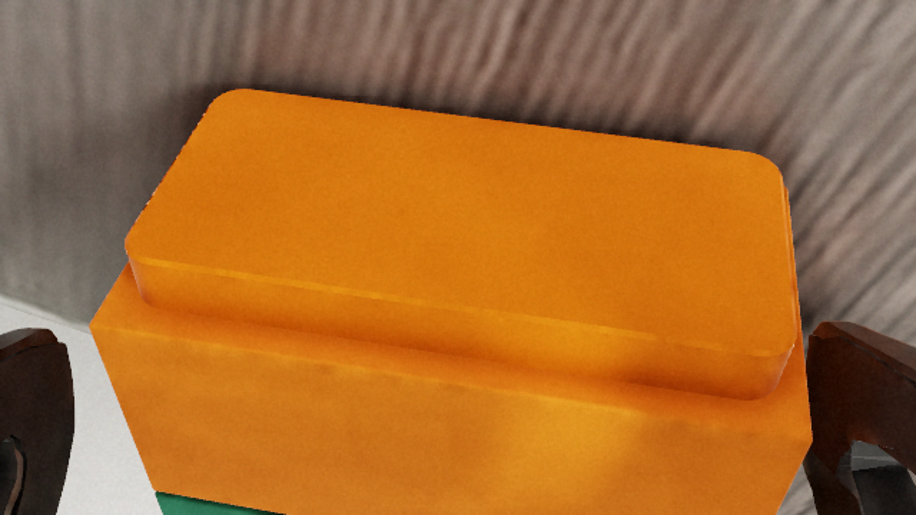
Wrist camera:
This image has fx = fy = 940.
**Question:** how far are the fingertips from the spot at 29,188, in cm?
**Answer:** 6.0 cm.

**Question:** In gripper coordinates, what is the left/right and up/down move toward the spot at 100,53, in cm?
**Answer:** 3.7 cm left, 3.6 cm up.

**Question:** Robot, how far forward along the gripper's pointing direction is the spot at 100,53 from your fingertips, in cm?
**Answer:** 1.3 cm.

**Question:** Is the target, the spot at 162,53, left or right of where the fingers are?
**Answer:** Left.

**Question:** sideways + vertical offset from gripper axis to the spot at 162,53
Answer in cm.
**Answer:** 3.0 cm left, 3.7 cm up.

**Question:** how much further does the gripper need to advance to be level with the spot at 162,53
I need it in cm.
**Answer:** 1.2 cm.

